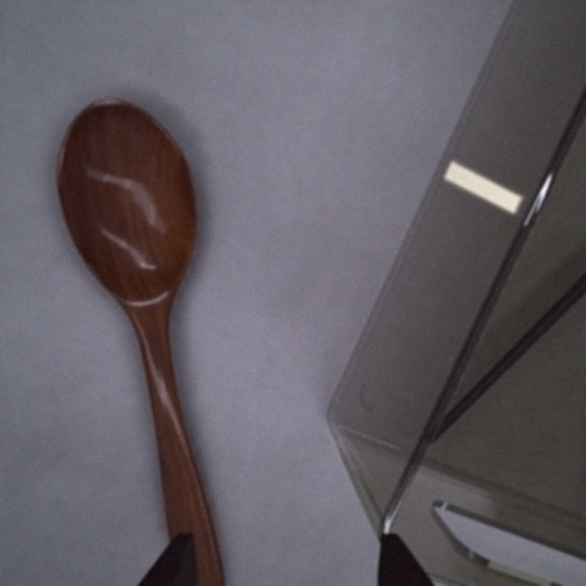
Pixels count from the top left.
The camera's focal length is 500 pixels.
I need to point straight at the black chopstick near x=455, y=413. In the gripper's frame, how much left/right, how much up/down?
right 6.0 cm, down 2.6 cm
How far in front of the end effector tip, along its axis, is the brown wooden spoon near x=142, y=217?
approx. 9.7 cm
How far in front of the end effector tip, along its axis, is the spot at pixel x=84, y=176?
approx. 9.2 cm
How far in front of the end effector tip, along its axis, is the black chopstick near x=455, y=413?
approx. 7.9 cm
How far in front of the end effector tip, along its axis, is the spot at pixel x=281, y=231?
approx. 10.6 cm
